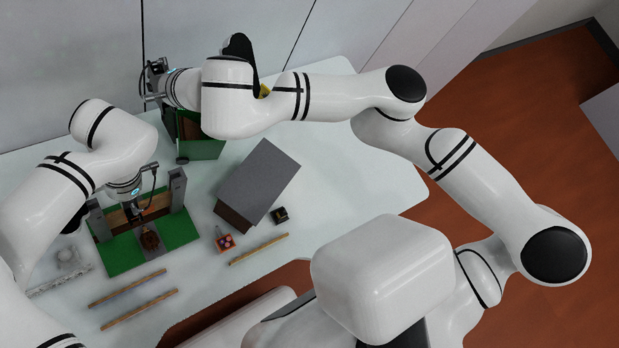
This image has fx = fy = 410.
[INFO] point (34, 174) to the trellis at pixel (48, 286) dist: 453 millimetres
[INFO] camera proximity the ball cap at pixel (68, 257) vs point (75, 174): point (75, 174)
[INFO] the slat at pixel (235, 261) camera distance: 881 millimetres
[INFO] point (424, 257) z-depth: 346 millimetres
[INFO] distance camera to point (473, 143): 491 millimetres
